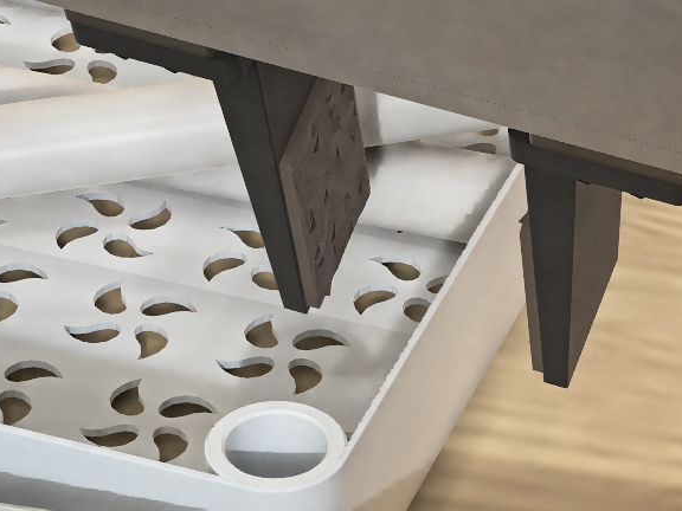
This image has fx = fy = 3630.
Question: Which of the point at x=660, y=142 and the point at x=450, y=226 is at the greater distance from the camera?
Answer: point at x=450, y=226

Question: From the camera, how far is the point at x=630, y=12 (m)? Roughly is fine. Just the number.
Answer: 0.47

Question: Estimate the camera's range to the point at x=256, y=121. Answer in m. Roughly is fine. Just the number.
Answer: 0.55

Question: Given 0.4 m, is the point at x=351, y=405 nearer the camera than that? True or false?
Answer: false

Question: So how far away from us is the point at x=666, y=172 in this picture (m)? Roughly is fine. Just the number.
Answer: 0.51

Question: So how far is the point at x=256, y=121 from the point at x=655, y=181 (m)? Roughly is fine. Just the number.
Answer: 0.07

